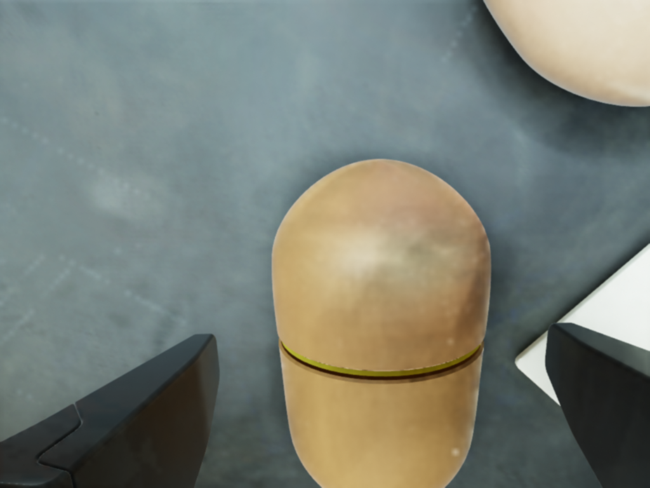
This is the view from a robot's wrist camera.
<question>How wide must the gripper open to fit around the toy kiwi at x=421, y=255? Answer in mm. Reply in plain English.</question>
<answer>The toy kiwi at x=421, y=255: about 40 mm.</answer>
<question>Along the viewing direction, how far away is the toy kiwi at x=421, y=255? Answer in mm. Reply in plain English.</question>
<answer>Close to 89 mm.</answer>
